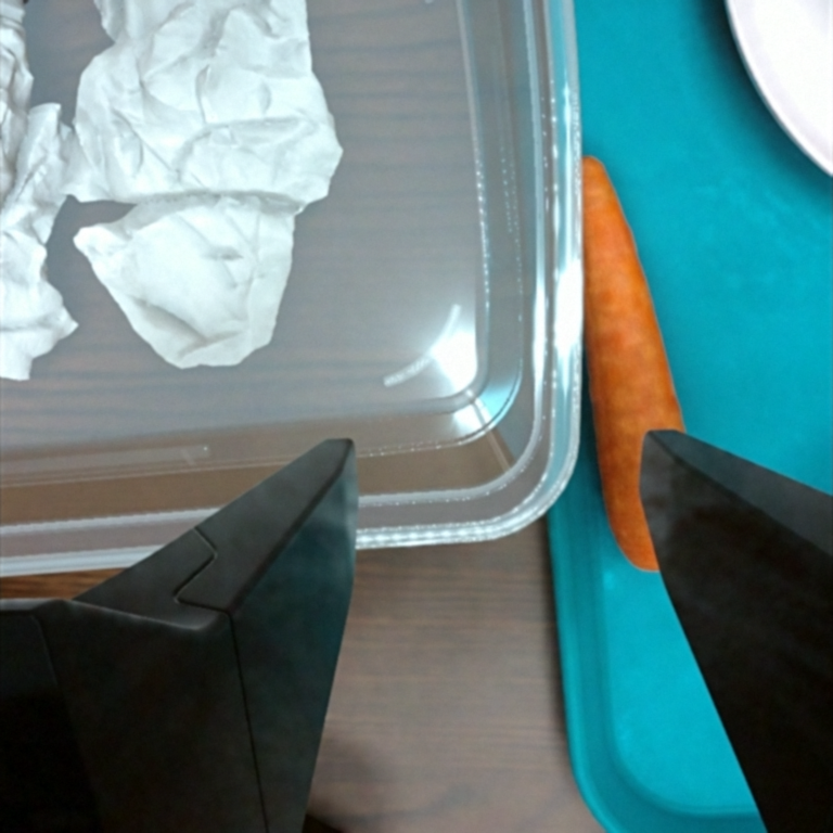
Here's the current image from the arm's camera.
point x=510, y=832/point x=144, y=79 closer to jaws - Point x=144, y=79.
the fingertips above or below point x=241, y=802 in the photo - Above.
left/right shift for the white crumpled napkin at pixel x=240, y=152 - 6 centimeters left.
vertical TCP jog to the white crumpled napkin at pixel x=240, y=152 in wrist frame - 3 centimeters up.
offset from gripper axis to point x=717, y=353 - 9 centimeters right / 3 centimeters down.
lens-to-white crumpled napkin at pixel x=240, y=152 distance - 22 centimeters.
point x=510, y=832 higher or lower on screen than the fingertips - Lower.
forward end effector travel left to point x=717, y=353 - 14 centimeters.
